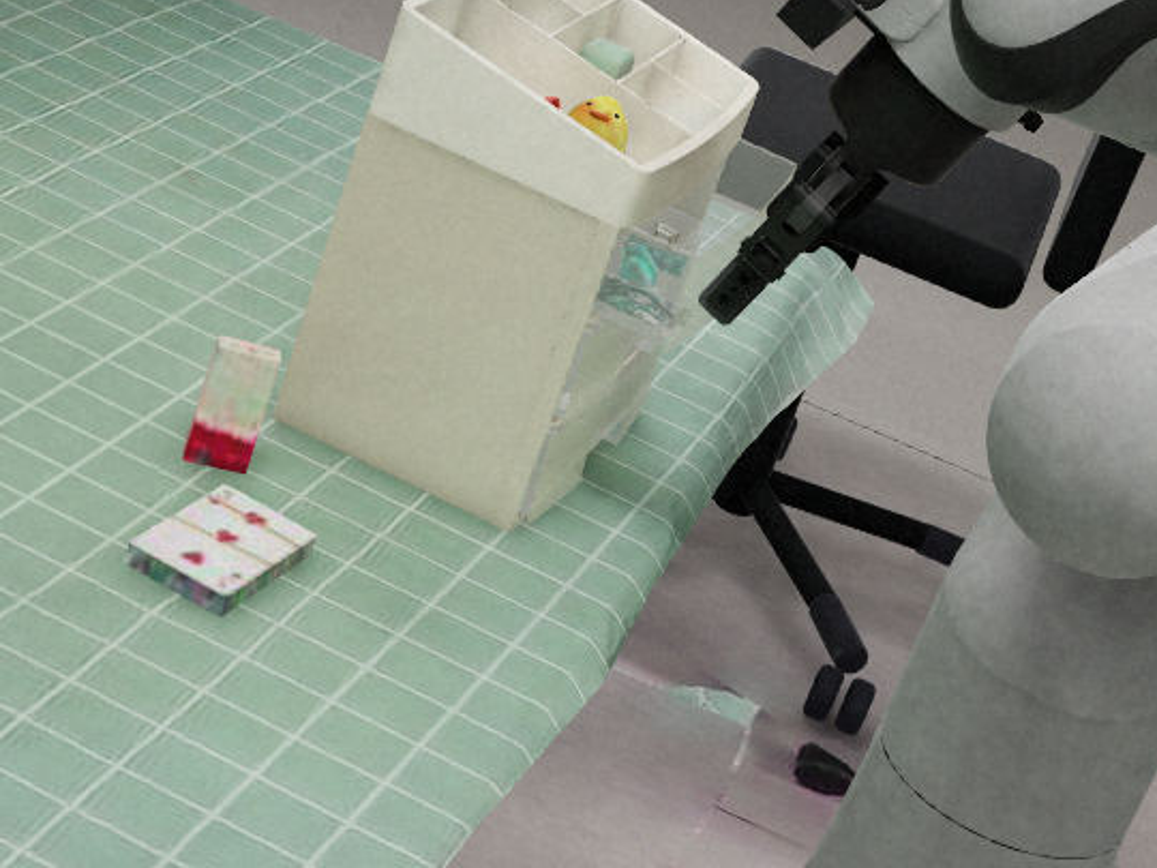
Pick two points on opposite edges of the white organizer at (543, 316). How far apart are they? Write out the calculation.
True size ≈ 31.6 cm
Opposite edges: (381, 470), (646, 4)
Apparent size = √((646 − 381)² + (470 − 4)²) = 536 px
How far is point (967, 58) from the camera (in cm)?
118.2
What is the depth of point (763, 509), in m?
2.957
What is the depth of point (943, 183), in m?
2.933
